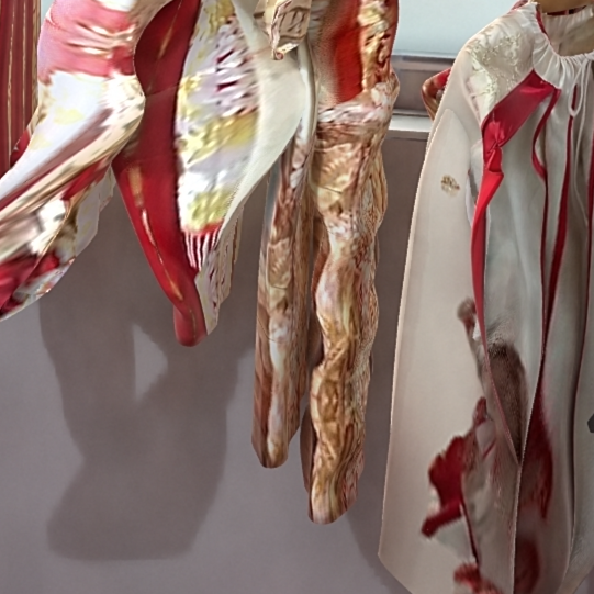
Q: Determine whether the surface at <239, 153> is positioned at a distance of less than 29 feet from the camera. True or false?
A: true
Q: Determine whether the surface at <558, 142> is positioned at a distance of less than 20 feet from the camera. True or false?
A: true
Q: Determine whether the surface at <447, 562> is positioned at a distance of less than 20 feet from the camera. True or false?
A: true
